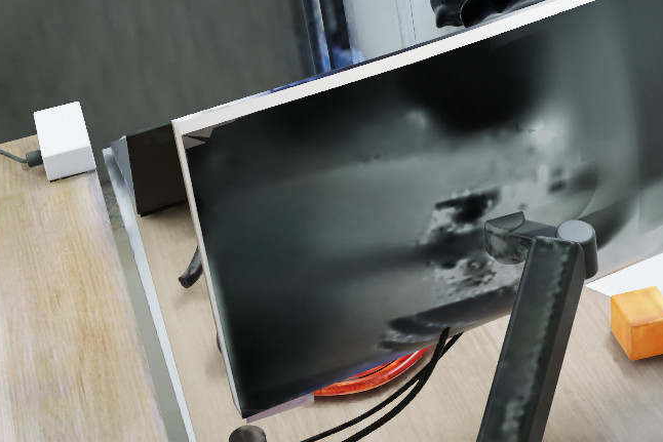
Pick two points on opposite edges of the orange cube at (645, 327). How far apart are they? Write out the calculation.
Physical size ~ 7.5 cm
Endpoints: (636, 290), (652, 355)
Size in pixels = sqrt((652 - 636)**2 + (355 - 290)**2) = 67 px
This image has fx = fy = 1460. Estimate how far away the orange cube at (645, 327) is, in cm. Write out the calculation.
Distance = focal length * physical size / size in pixels = 1460 * 7.5 / 67 = 163.4 cm
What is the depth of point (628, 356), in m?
1.647
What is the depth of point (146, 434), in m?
1.623
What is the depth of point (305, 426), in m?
1.650
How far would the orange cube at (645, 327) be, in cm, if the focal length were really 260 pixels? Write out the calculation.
Distance = focal length * physical size / size in pixels = 260 * 7.5 / 67 = 29.1 cm
